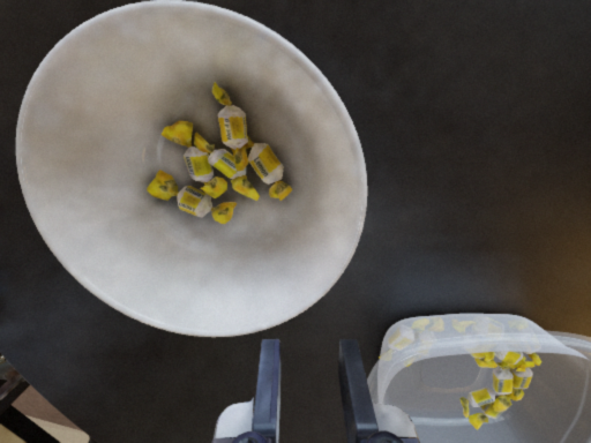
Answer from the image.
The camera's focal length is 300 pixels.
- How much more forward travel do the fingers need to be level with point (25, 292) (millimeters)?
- About 122 millimeters.
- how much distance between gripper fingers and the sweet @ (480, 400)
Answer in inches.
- About 9 inches.
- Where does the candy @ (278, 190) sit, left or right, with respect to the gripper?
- Left.
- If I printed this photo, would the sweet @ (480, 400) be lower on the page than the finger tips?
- Yes.
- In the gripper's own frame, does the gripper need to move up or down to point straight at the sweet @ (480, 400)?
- Down.
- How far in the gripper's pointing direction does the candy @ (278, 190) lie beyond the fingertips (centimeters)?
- About 10 centimeters.
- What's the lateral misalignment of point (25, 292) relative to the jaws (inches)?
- Left by 9 inches.
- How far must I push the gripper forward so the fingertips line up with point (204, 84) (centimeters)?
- About 10 centimeters.
